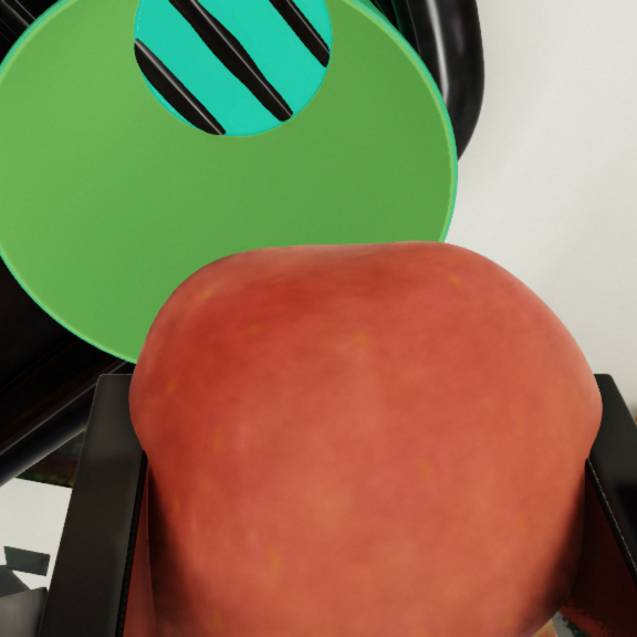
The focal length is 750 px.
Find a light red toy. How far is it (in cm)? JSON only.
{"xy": [343, 434], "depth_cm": 6.5}
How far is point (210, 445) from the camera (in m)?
0.07
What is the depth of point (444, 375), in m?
0.07
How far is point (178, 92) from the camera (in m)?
0.19
